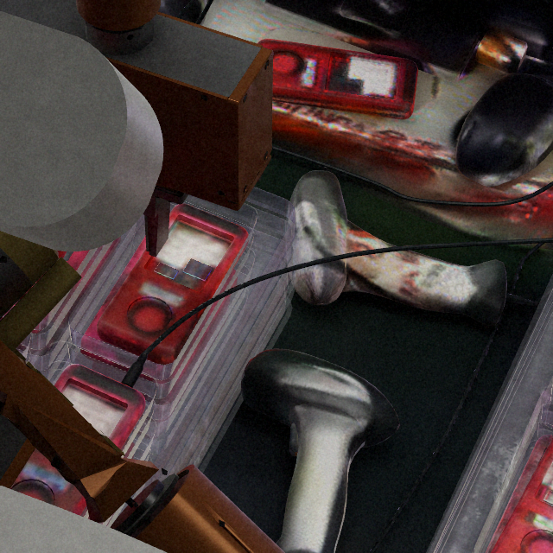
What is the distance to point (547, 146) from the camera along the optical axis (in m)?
1.493

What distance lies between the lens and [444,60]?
154.3cm

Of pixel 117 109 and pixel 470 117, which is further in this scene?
pixel 470 117

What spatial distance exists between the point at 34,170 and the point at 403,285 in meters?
0.953

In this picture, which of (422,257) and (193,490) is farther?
(422,257)

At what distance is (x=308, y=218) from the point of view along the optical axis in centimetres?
140.6

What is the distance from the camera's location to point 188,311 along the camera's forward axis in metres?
1.305

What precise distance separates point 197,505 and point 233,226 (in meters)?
0.452

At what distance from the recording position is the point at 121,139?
463 millimetres

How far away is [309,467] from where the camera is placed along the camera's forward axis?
130.5 centimetres

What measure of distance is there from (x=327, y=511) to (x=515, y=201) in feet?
0.957

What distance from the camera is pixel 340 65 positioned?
153.3 cm

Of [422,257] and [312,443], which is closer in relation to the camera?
[312,443]

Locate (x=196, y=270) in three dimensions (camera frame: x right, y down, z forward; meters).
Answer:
(-0.048, -0.004, 1.330)

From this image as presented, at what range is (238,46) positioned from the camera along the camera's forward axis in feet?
3.784

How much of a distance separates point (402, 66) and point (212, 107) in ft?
1.366

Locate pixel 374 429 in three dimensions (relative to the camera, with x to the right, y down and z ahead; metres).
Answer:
(0.058, 0.091, 1.325)
